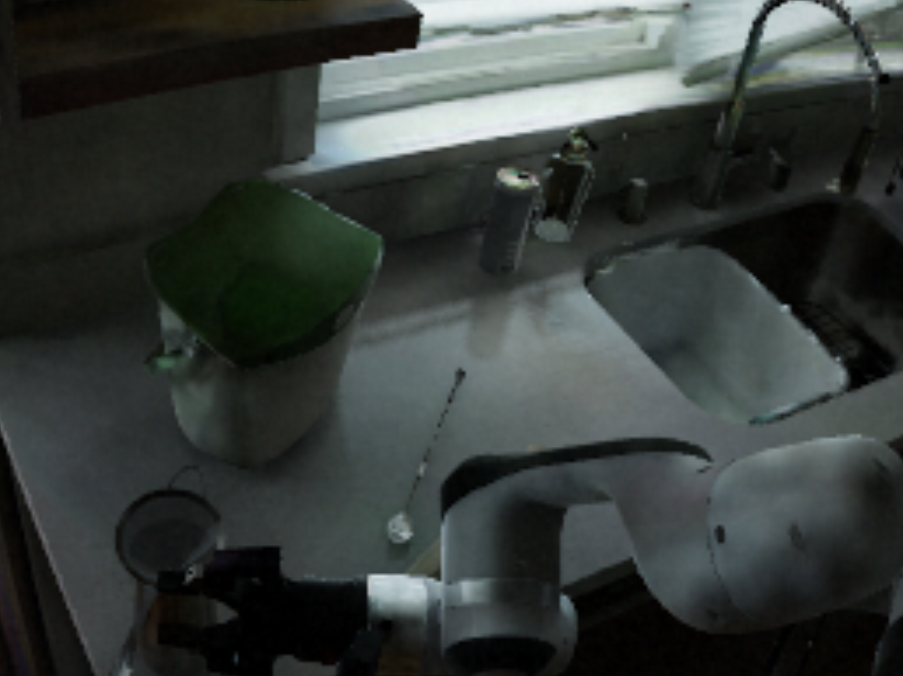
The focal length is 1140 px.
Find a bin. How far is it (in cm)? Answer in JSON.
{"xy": [243, 390], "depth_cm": 119.6}
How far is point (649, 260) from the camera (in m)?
1.73
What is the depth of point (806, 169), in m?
1.94
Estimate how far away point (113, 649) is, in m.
1.12
